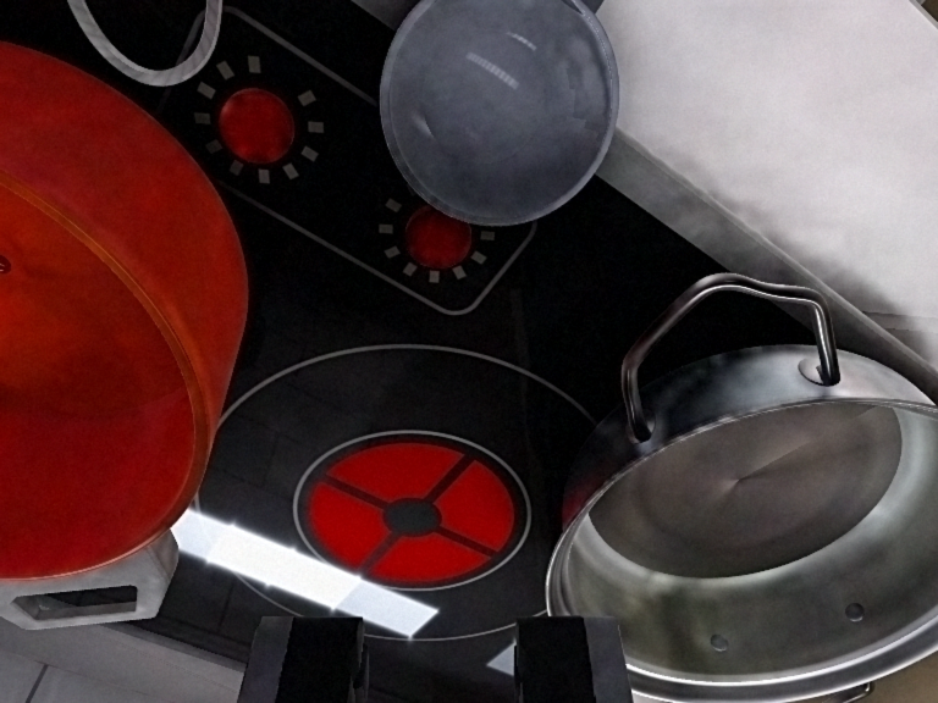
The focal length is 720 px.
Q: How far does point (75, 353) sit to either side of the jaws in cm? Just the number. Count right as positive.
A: -7.5
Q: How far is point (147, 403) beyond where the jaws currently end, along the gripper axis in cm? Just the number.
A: 5.2
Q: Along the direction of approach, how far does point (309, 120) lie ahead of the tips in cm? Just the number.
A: 5.7
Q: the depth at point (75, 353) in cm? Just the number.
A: 14.6
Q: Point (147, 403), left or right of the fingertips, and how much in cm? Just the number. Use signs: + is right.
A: -6.4
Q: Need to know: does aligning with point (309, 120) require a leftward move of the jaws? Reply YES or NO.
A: YES
